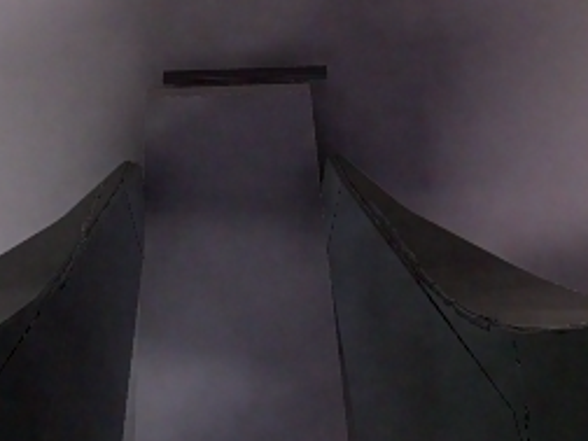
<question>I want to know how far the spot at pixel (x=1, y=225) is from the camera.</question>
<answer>~6.3 in</answer>
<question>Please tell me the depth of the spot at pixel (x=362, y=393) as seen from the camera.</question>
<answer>~4.8 in</answer>
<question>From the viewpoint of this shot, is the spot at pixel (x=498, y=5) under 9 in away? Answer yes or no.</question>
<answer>Yes</answer>
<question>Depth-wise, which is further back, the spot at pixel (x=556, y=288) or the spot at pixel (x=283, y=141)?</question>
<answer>The spot at pixel (x=283, y=141)</answer>
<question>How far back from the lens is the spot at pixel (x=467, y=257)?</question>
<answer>~3.6 in</answer>
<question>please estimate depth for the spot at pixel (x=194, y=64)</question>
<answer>~5.3 in</answer>
